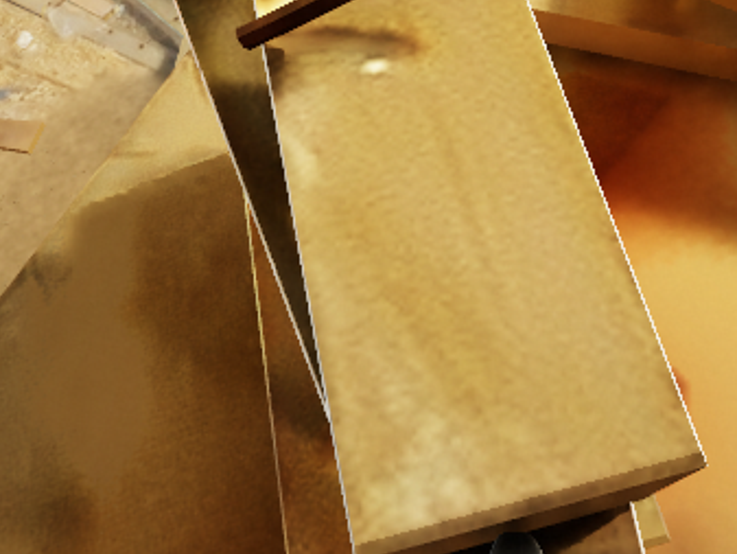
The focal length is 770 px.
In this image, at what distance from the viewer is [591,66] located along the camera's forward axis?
0.254 metres

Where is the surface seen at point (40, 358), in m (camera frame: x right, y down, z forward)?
(-0.095, 0.023, 0.247)

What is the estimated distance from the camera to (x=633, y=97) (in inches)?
9.71

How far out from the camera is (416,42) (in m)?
0.118

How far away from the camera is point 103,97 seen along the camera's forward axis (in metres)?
1.281

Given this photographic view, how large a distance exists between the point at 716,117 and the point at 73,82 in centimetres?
124.3

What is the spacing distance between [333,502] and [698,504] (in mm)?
98

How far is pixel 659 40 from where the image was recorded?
238mm

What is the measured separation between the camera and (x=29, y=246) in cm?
119.7

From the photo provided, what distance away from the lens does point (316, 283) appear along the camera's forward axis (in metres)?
0.106

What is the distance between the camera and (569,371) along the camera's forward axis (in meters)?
0.095

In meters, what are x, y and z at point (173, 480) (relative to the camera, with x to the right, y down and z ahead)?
(-0.051, 0.055, 0.226)

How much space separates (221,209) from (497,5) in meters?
0.154

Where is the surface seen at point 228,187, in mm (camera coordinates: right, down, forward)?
(-44, -30, 259)

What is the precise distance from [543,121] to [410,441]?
49mm

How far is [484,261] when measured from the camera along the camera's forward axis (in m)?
0.103
